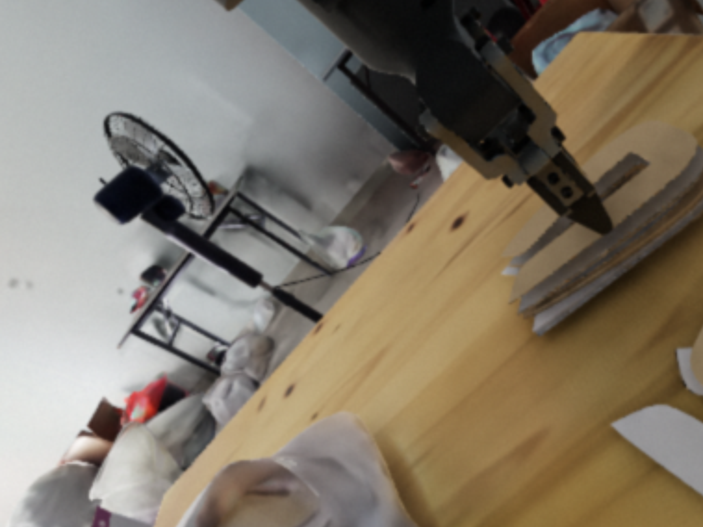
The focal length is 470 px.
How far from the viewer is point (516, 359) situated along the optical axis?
0.271 meters

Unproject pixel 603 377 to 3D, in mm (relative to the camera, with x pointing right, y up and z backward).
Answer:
(127, -57, -213)

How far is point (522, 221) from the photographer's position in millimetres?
349

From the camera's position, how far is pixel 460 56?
16.1cm

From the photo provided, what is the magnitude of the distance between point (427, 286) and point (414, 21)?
270 millimetres

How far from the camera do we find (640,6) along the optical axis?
1148 mm

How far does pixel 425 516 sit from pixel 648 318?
165mm

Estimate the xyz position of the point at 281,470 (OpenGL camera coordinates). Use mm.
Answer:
(-40, -134, -311)

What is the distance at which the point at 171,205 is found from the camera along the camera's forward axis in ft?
5.254

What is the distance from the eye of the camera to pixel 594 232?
231 mm

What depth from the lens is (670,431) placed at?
0.170 m

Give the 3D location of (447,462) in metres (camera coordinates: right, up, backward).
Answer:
(0.061, -0.119, -0.270)

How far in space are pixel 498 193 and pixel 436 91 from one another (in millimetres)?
259

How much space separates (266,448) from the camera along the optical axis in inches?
19.70

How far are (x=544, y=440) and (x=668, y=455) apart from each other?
6.4 centimetres

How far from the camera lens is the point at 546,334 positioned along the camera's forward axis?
10.29 inches
